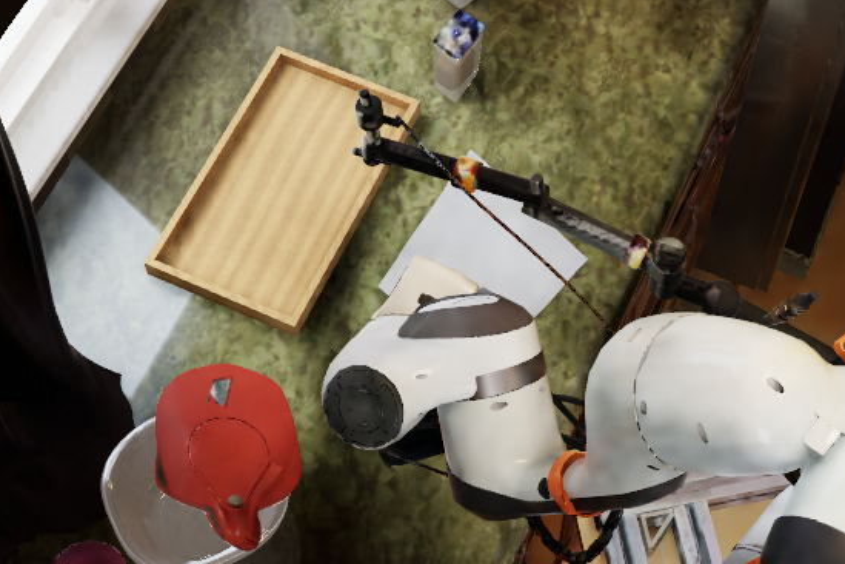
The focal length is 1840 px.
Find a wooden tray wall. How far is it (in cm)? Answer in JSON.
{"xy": [176, 276], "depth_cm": 194.7}
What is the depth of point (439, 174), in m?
1.73
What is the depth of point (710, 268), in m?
2.98
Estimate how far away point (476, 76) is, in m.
2.10
